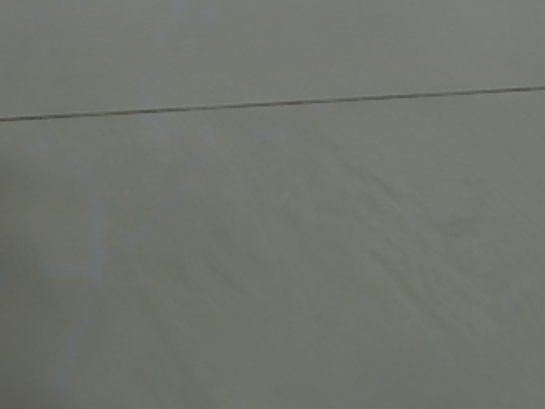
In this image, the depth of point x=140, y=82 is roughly 290 mm.
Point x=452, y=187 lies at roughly 260 mm from the camera.
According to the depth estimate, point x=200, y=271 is 223 mm from the camera.
